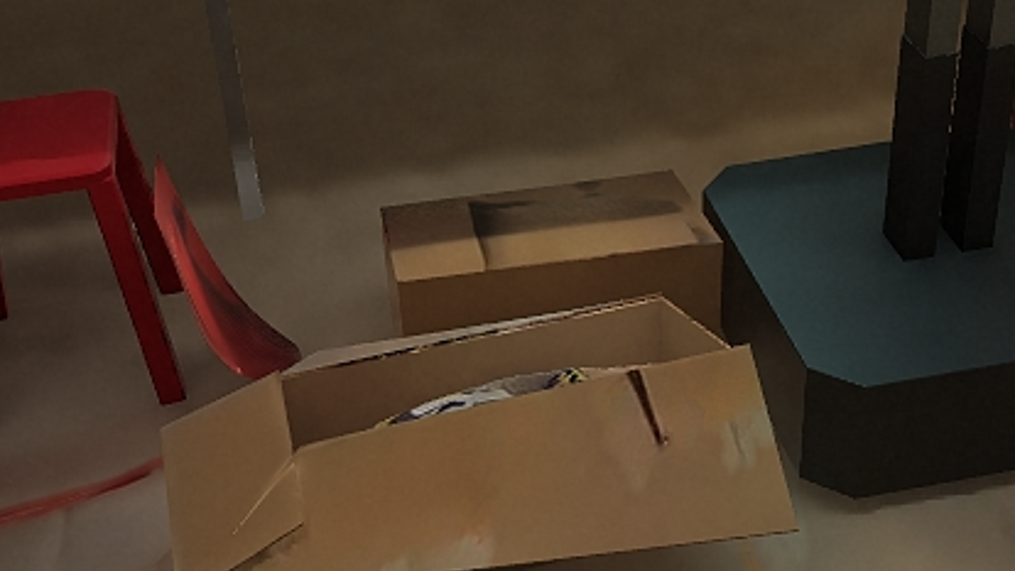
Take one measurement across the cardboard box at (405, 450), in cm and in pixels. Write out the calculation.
Physical size ≈ 83.8 cm
Endpoints: (164, 480), (766, 407)
Size in the image = √((766 - 164)² + (480 - 407)²) = 606 px
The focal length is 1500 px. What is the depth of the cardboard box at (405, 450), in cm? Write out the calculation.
Distance from the camera = focal length · physical size / size in the image = 1500 · 83.8 / 606 = 207.4 cm
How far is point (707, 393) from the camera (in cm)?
210.6
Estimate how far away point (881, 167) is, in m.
2.526
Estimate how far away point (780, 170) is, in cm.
254.1
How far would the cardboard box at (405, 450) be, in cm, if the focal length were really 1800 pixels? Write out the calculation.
Distance from the camera = focal length · physical size / size in the image = 1800 · 83.8 / 606 = 248.9 cm
